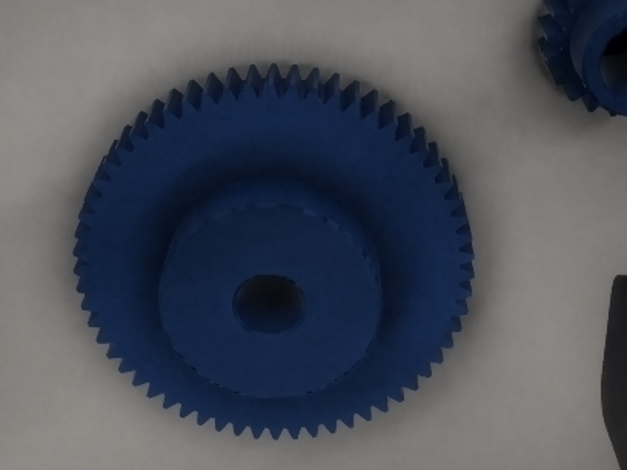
<question>Distance of point (x=421, y=374) from camera < 9.2 cm? (yes/no)</question>
<answer>No.</answer>
<question>Give the depth of point (x=620, y=366) relative to the camera. Tell me briefly.</question>
<answer>Roughly 16.3 cm.</answer>
<question>Would you say point (x=92, y=367) is behind point (x=252, y=220), depth-wise, from the camera's view? (yes/no)</question>
<answer>Yes.</answer>
